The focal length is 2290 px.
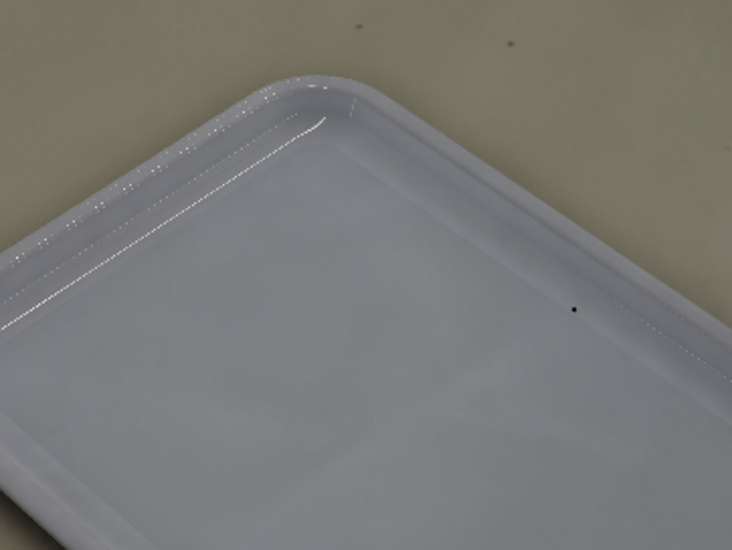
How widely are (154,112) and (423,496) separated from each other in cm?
19.0

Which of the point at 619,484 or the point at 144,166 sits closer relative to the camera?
the point at 619,484

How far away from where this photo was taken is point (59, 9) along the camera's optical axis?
0.82 m

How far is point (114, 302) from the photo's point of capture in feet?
2.34

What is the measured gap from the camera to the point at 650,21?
31.80 inches

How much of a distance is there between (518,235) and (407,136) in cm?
5.4

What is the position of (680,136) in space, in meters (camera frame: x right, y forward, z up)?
(0.105, 0.766, 0.046)

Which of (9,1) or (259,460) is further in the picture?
(9,1)

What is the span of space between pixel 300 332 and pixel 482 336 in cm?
5.6

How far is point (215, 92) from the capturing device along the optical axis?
785 mm

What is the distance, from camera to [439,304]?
71.1 centimetres

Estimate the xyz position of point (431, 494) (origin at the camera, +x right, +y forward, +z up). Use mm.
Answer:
(19, 660, -63)

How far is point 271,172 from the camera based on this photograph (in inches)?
29.65

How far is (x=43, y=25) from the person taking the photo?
810 millimetres

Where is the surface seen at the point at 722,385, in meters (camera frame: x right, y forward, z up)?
(0.107, 0.683, -0.033)

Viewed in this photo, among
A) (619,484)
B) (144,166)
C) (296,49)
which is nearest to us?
(619,484)

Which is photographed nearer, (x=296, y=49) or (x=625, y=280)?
(x=625, y=280)

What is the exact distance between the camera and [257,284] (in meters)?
0.72

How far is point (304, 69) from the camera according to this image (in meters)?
0.79

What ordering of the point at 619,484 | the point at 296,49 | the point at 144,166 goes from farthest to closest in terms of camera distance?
the point at 296,49 > the point at 144,166 > the point at 619,484

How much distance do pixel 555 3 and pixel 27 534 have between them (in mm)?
287

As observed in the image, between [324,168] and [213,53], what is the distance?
0.07 metres

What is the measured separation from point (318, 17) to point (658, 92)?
124 mm
